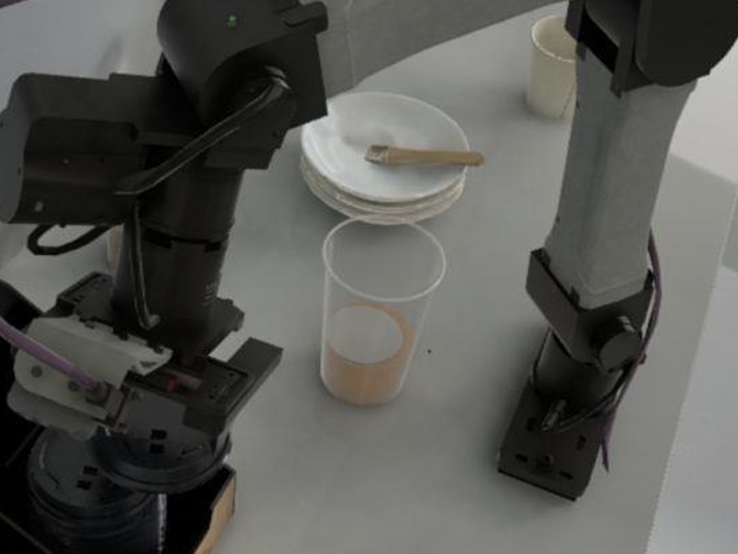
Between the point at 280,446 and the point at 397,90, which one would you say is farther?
the point at 397,90

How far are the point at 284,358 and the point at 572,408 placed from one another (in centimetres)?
23.6

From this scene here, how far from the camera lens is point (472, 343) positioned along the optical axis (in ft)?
3.313

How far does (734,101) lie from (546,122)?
9.10 inches

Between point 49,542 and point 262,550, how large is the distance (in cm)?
15.3

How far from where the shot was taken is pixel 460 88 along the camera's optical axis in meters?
1.278

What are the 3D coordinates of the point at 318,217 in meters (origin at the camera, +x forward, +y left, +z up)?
(1.100, 0.047, 0.055)

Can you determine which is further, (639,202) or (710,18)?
(639,202)

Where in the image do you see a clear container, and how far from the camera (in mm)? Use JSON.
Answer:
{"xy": [375, 268], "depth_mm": 938}

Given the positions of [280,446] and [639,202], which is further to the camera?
[280,446]

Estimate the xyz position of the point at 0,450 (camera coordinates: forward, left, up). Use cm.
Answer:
(84.7, 26.9, -12.7)

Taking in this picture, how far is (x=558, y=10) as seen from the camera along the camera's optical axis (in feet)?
4.652

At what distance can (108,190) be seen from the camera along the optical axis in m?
0.572

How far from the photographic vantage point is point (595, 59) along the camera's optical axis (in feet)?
2.299

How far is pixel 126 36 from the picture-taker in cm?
107.3

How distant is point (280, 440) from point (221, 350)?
10.3 centimetres

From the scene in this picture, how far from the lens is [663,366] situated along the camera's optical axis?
1.019m

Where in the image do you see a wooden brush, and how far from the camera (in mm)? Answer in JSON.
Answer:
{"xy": [401, 154], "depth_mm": 1109}

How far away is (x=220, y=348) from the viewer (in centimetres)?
96.9
